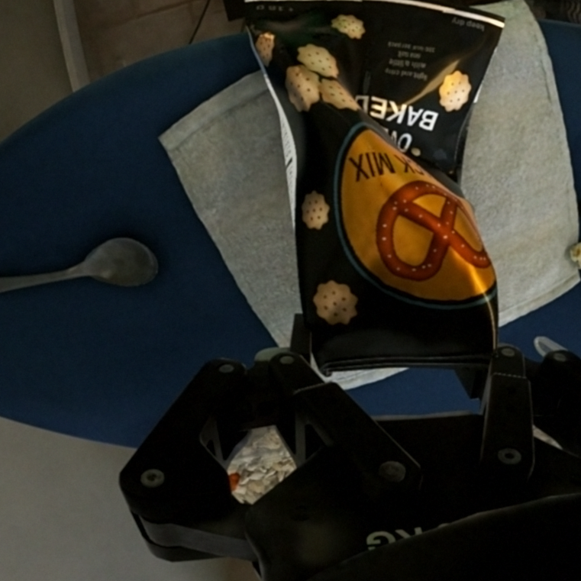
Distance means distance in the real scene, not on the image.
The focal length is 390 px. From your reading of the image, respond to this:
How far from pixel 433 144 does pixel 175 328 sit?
20.5cm

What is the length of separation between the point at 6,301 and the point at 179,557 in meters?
0.28

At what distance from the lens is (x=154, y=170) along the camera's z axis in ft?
0.70

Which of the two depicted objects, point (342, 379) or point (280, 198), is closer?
point (280, 198)

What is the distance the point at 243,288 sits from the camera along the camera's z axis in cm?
25.0

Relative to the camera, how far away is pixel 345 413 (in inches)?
3.52

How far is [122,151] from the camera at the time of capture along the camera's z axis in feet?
0.68

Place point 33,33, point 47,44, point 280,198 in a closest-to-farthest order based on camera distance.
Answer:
point 280,198 → point 33,33 → point 47,44

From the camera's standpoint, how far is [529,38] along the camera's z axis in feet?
0.55

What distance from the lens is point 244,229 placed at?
23.0 cm

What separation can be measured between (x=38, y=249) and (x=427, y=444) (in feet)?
0.88

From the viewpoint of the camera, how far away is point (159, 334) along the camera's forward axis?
0.898ft

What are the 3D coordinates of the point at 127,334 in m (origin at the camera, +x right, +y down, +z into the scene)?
(-0.120, 0.033, 0.274)

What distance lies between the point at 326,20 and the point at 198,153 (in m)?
0.10

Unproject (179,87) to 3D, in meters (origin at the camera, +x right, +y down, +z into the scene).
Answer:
(-0.063, -0.109, 0.190)

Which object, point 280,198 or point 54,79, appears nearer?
point 280,198

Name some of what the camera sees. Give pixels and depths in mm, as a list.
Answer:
- silver spoon (118, 269): 244 mm
- black packet (353, 83): 143 mm

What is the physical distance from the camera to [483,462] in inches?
2.76
